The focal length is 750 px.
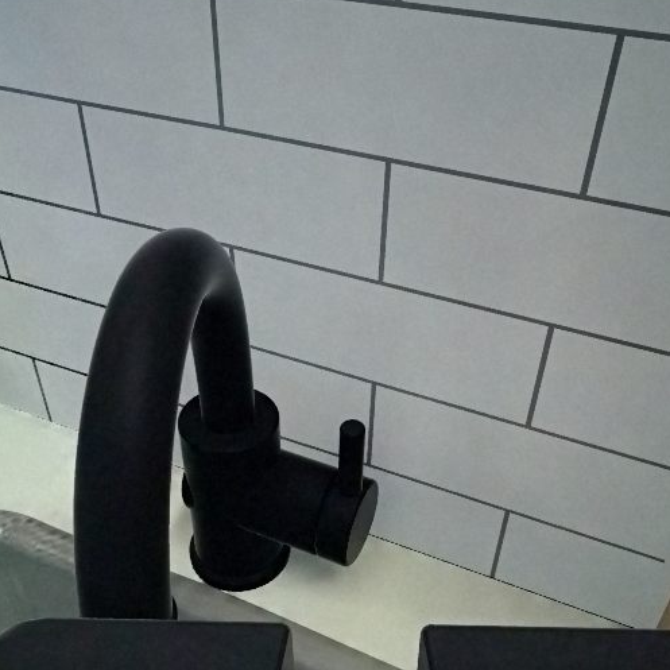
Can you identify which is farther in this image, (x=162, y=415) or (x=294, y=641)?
(x=294, y=641)

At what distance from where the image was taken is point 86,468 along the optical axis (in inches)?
5.04

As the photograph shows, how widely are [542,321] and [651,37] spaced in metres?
0.07

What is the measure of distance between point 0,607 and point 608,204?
0.869ft

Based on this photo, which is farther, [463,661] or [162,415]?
[162,415]

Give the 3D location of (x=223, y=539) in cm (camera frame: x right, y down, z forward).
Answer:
(-3.7, 6.8, 24.7)

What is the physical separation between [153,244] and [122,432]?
0.04 meters

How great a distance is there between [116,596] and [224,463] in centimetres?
9.7

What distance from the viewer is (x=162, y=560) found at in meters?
0.13

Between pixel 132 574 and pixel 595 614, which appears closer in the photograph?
pixel 132 574

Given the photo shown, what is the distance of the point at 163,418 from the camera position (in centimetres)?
13.3

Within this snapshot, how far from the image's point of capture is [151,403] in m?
0.13

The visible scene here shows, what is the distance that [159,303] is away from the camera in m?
0.14

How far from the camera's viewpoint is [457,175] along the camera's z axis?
19.1 centimetres

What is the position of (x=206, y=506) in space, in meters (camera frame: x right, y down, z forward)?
(-0.041, 0.055, 0.240)

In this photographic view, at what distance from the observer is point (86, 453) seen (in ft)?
0.42

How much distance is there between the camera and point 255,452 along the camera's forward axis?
228 mm
